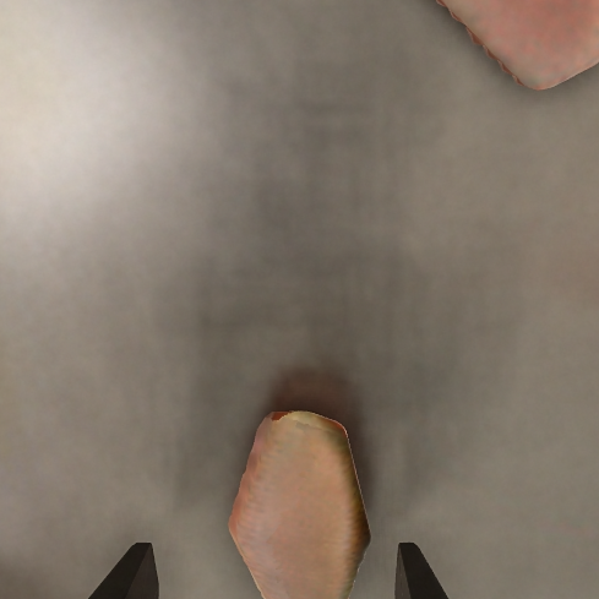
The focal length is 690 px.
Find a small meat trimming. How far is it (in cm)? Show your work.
Location: (310, 542)
Edge pixels: (236, 495), (371, 539)
Apparent span = √((371 - 236)² + (539 - 495)²) = 142 px
True span ≈ 2.7 cm
Distance from the camera = focal length · true span / apparent span = 690 · 2.7 / 142 = 13.1 cm
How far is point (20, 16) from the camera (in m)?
0.092
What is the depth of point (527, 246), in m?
0.108
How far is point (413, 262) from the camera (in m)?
0.109
